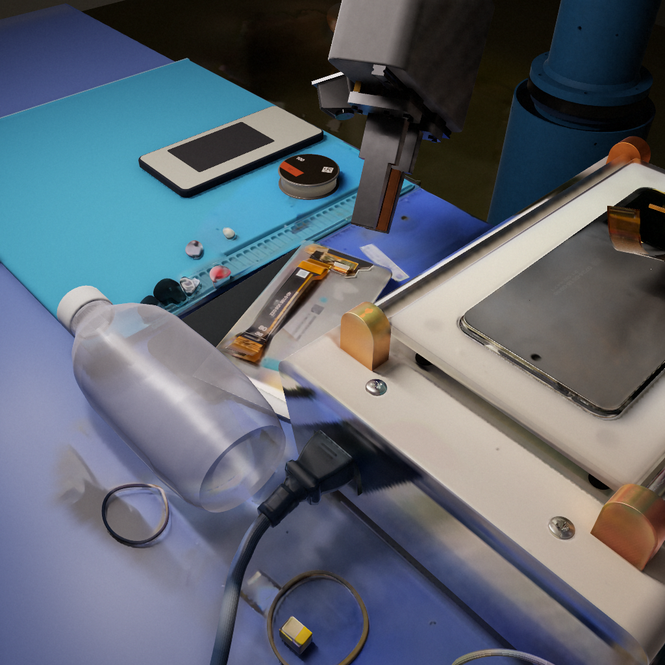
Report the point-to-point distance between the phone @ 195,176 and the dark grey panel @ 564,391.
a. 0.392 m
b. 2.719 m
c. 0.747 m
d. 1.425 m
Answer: a. 0.392 m
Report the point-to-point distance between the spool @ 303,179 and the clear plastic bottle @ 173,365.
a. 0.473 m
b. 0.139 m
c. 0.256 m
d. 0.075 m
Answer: c. 0.256 m
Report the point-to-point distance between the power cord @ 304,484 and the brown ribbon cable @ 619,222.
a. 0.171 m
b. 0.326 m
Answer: a. 0.171 m
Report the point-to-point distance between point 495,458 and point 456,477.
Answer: 0.018 m
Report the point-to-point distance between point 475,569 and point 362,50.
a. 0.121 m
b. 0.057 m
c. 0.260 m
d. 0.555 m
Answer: c. 0.260 m
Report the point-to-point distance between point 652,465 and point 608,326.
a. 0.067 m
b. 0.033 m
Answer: a. 0.067 m
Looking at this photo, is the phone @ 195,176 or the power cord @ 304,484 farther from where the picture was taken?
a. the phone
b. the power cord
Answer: a. the phone
